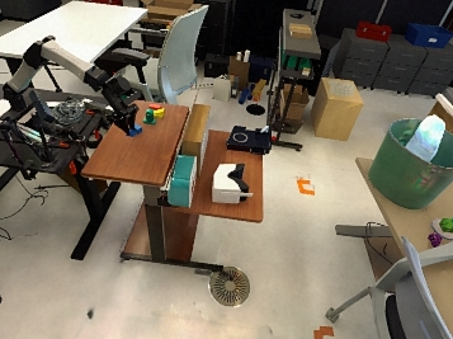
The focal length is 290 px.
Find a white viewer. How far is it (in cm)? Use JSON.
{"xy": [229, 178], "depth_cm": 128.5}
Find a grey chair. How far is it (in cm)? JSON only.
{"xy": [168, 80], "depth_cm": 202.3}
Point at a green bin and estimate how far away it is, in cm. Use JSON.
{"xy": [415, 175], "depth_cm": 128.0}
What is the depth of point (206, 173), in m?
1.432
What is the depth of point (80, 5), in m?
2.577
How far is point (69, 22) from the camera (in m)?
2.244
